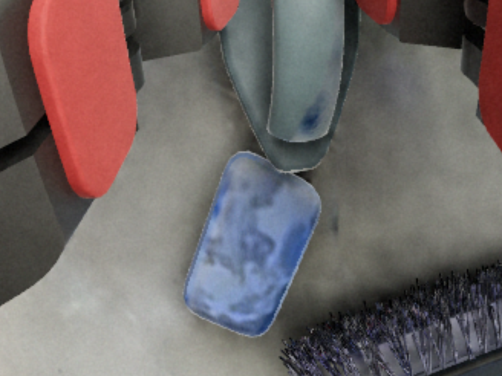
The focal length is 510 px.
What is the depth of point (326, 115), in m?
0.17
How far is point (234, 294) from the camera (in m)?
0.20
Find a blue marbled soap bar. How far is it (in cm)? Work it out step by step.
Location: (256, 234)
Edges: (203, 225), (298, 265)
Span in the image = sqrt((298 - 203)^2 + (265 - 225)^2) = 103 px
Physical span: about 4.2 cm
Depth = focal length * physical span / span in the image = 510 * 4.2 / 103 = 20.8 cm
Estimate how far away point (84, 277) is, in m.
0.23
